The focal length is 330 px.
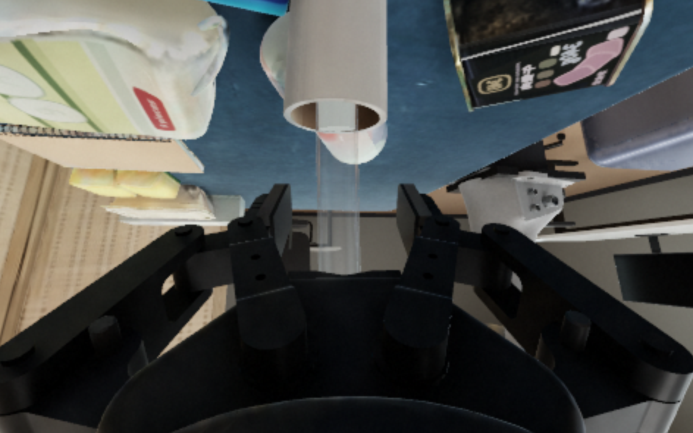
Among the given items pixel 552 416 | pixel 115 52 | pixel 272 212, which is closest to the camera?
pixel 552 416

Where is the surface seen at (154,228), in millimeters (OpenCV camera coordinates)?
(-542, 16, 961)

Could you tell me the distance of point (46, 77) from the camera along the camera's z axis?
0.16m

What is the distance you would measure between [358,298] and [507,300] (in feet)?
0.18

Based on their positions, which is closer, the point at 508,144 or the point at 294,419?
the point at 294,419

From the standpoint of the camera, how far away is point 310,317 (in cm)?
7.8

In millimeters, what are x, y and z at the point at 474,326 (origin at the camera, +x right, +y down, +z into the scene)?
(28, 22, 75)

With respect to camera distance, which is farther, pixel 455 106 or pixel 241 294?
pixel 455 106

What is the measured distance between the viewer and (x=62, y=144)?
42.3 cm

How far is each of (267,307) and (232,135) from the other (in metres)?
0.40

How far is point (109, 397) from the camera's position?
6.9cm

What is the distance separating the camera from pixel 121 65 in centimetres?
16.4

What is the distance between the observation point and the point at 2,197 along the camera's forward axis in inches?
31.16

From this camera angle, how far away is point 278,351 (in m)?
0.06

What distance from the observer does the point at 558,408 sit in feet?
0.20

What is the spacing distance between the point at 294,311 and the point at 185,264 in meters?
0.06

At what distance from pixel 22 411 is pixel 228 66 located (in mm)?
261
